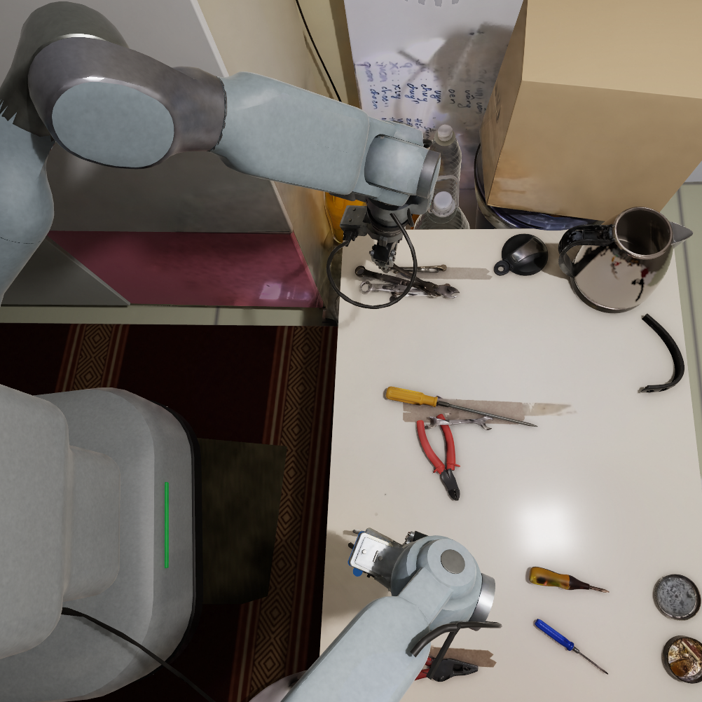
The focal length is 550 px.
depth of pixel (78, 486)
29.8in
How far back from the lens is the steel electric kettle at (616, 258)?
35.0in
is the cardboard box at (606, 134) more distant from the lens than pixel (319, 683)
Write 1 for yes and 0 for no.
1
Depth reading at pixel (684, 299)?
52.3in
